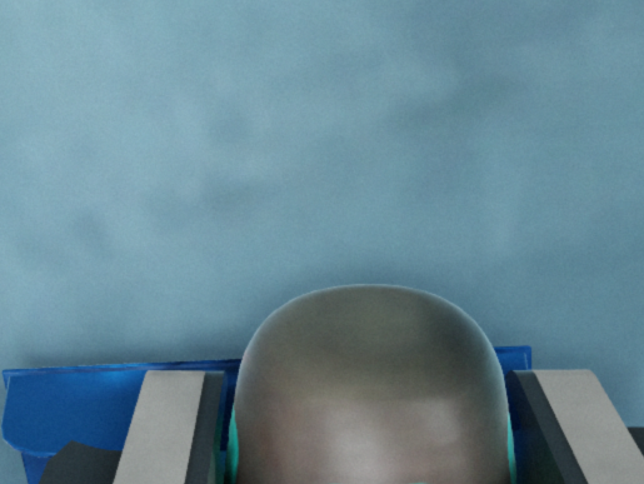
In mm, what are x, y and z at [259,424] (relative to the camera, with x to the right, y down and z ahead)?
(-4, 13, 72)

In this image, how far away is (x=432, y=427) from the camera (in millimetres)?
70

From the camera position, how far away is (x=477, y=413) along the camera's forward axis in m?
0.071

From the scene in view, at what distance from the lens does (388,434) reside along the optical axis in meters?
0.069

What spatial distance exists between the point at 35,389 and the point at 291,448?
0.101 ft

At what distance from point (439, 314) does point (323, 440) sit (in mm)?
14

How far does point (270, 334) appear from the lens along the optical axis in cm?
7.6

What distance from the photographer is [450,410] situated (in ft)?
0.231

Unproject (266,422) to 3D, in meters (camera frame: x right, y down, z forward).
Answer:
(-0.004, 0.013, 0.072)

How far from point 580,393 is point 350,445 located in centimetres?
2.4

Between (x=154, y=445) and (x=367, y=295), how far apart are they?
0.065ft

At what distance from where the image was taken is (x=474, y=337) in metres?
0.076

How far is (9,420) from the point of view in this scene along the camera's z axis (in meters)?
0.086

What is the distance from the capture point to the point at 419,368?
71 millimetres

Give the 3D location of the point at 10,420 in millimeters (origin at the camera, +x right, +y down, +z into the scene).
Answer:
(-26, 15, 86)

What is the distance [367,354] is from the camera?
72 mm

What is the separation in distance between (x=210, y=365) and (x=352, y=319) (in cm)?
2.2
